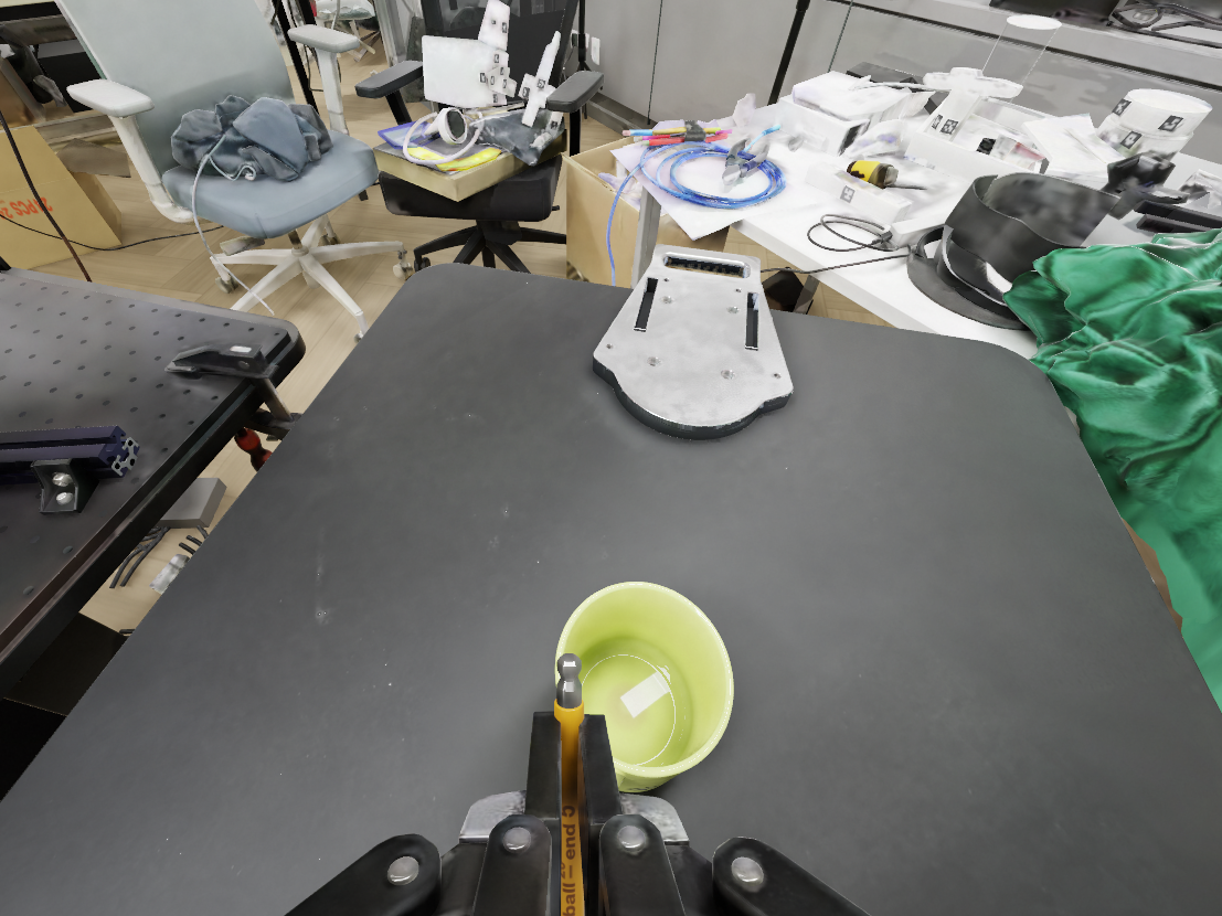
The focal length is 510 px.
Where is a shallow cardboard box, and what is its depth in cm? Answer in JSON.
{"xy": [522, 144], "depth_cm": 137.9}
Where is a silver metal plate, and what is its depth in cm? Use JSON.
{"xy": [656, 377], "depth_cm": 48.1}
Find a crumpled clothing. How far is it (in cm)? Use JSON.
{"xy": [297, 130], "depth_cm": 136.6}
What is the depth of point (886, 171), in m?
0.76
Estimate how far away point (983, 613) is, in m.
0.36
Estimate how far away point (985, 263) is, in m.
0.67
